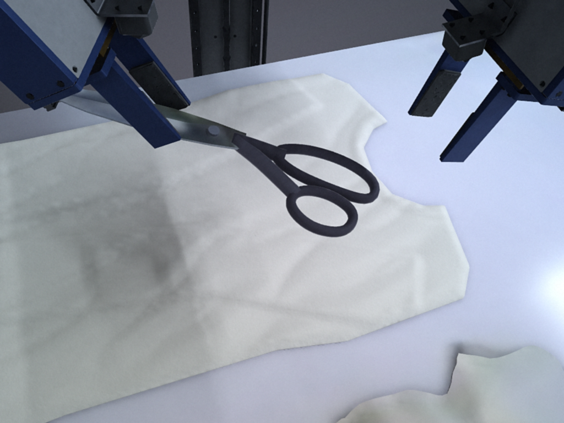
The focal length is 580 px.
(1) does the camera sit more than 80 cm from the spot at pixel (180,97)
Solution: No.
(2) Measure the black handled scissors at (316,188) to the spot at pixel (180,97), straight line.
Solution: 13.7 cm.
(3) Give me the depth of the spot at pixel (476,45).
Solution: 42.8 cm.
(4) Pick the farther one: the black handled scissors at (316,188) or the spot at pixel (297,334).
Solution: The spot at pixel (297,334).
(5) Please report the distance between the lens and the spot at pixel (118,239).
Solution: 62.0 cm.
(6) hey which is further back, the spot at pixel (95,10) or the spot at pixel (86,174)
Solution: The spot at pixel (86,174).
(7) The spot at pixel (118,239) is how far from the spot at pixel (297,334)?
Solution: 21.7 cm.
